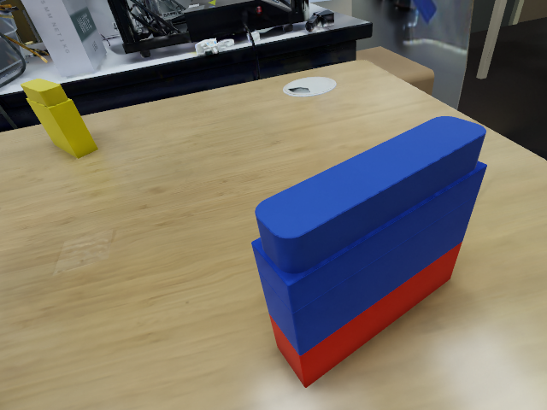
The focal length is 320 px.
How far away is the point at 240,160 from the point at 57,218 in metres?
0.21

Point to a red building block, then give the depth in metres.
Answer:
(432, 273), 0.203 metres

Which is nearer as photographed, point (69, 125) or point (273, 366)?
point (273, 366)

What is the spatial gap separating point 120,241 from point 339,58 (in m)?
0.68

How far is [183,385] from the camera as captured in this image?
195 millimetres

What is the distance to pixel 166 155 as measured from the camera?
0.44 meters

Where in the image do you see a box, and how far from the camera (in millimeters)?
(73, 43), 681 millimeters

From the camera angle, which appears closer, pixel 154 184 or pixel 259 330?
pixel 259 330

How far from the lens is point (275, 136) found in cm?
43.7

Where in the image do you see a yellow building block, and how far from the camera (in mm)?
(66, 120), 438 mm

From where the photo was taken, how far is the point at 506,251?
0.785ft

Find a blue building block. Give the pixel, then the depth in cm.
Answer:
[349,295], 15.6 cm

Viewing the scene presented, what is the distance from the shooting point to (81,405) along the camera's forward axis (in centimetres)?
19.4

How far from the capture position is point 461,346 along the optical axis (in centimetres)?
19.1

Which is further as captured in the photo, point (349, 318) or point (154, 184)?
point (154, 184)

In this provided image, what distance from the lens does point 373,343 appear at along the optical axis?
0.20 meters

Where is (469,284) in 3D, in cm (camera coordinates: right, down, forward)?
(13.5, 5.5, 22.2)

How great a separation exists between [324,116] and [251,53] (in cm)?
34.7

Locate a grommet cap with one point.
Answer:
[320,83]

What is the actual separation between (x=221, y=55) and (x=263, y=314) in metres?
0.64

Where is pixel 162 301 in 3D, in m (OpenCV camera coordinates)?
(-0.084, 0.074, 0.246)

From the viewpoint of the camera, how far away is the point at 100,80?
69.5 centimetres
